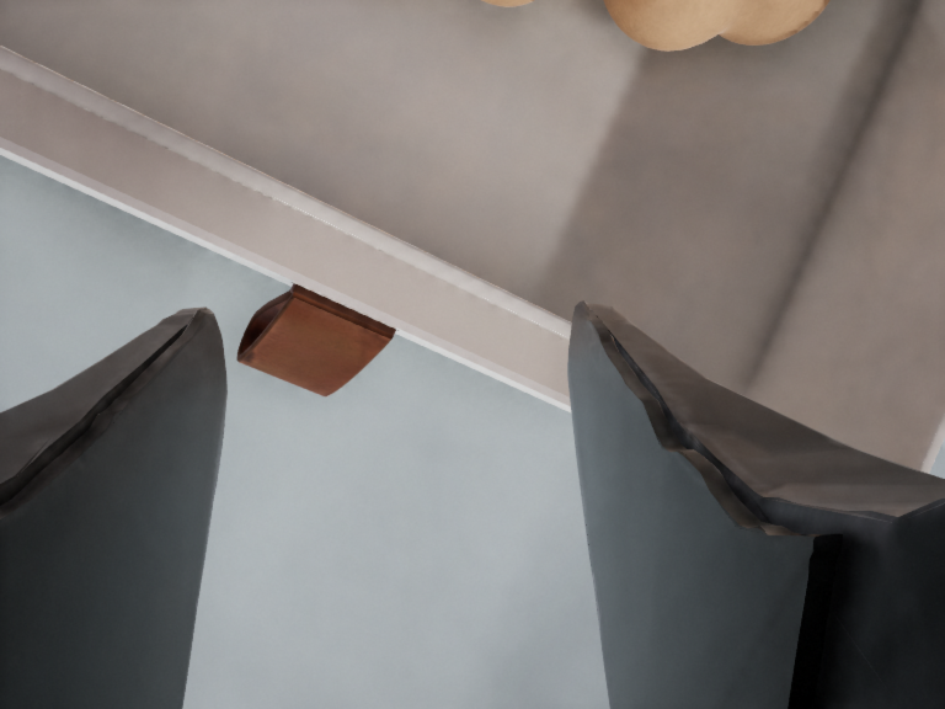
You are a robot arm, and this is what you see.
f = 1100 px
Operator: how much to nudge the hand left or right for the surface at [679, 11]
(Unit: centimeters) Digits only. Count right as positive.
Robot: 5.7
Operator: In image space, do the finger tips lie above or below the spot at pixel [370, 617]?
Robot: above
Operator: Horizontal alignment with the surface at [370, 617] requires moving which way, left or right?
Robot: left
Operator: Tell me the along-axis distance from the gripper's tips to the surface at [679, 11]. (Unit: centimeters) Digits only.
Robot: 10.3
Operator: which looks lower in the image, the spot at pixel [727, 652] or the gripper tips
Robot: the spot at pixel [727, 652]
